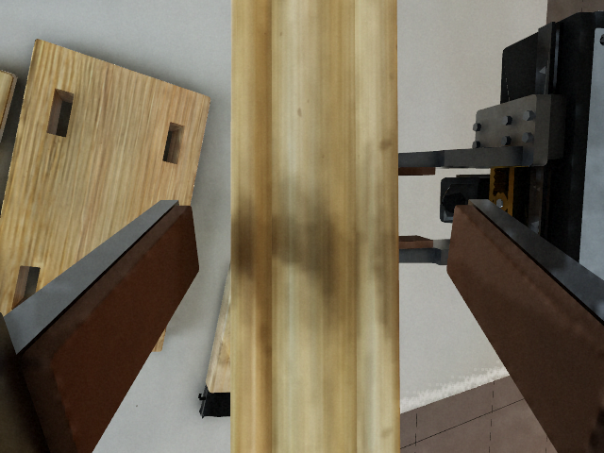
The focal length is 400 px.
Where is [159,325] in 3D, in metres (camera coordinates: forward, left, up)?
(0.065, 0.023, -0.016)

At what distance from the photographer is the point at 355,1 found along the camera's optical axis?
0.083 m

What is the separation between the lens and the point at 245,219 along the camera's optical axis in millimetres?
82

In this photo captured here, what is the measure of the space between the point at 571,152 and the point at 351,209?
11.5cm

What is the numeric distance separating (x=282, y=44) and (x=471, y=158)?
98mm

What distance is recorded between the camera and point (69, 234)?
0.314m

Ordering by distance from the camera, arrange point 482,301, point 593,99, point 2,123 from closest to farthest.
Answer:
1. point 482,301
2. point 593,99
3. point 2,123

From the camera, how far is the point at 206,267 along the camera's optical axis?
397mm

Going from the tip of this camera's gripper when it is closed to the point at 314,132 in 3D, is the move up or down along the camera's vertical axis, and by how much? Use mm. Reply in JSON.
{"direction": "up", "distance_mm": 21}

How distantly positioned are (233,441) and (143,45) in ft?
1.175

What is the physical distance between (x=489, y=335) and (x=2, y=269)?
1.118ft

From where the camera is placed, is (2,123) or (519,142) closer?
(519,142)

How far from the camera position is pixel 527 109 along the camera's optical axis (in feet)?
0.500

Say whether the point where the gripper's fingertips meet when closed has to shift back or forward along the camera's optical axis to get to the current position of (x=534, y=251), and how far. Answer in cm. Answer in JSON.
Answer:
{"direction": "back", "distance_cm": 2.6}

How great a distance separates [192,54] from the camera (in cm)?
37.1

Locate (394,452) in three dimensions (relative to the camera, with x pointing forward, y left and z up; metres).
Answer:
(0.080, -0.019, -0.045)

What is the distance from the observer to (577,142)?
14.9cm

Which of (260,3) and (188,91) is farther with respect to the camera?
(188,91)

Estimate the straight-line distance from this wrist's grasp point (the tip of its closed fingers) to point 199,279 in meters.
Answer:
0.333

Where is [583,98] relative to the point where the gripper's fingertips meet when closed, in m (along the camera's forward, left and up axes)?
(0.064, -0.099, 0.049)

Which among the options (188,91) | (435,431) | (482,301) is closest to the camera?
(482,301)

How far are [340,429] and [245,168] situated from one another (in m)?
0.056

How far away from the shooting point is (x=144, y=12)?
0.349 meters

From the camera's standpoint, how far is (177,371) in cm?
39.2

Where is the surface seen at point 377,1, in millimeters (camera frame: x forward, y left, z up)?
(81, -15, 46)

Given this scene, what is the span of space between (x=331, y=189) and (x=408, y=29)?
0.492 metres

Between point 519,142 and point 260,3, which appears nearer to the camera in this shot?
point 260,3
